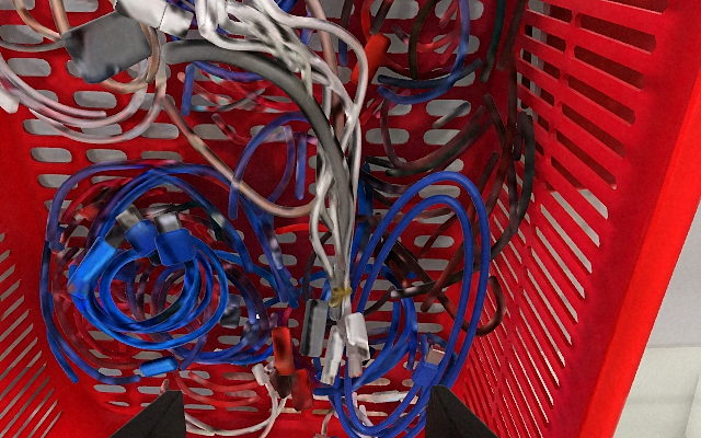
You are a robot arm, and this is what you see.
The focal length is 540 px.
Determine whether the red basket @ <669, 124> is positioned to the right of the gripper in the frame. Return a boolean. True
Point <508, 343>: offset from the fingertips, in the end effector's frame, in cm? 8 right, 6 down and 10 forward
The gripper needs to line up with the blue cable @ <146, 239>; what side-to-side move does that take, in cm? 7 left
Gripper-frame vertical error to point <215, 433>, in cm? 19 down
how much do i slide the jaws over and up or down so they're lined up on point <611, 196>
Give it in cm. 8 right and 2 up
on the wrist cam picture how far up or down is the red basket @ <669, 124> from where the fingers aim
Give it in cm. 5 up
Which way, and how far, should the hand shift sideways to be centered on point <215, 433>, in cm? 7 left
